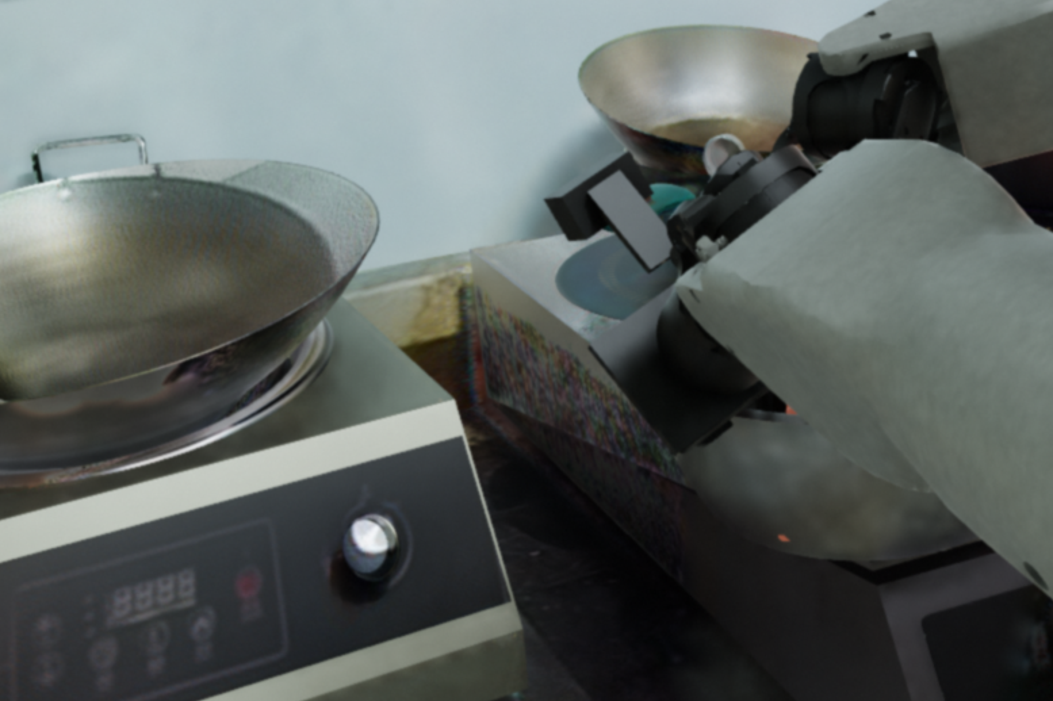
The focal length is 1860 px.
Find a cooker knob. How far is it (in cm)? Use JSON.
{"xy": [363, 551], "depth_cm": 110.4}
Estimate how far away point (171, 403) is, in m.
1.115
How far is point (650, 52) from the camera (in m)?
1.547
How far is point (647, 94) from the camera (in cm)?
153.5
